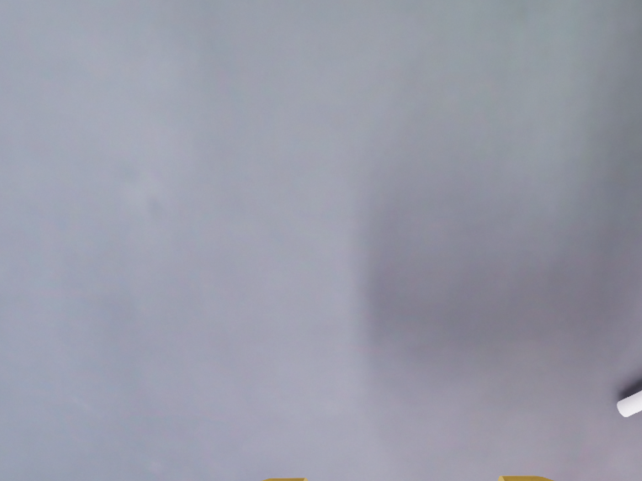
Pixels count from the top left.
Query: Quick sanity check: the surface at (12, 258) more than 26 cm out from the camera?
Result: nope
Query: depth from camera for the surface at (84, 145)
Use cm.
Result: 14.1
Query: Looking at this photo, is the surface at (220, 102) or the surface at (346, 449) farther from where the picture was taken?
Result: surface at (346, 449)
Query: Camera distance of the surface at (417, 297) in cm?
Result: 14.9
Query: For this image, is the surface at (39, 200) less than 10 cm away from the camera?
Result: nope
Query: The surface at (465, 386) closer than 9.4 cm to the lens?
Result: nope
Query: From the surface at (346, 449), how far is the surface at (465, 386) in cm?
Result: 3.3
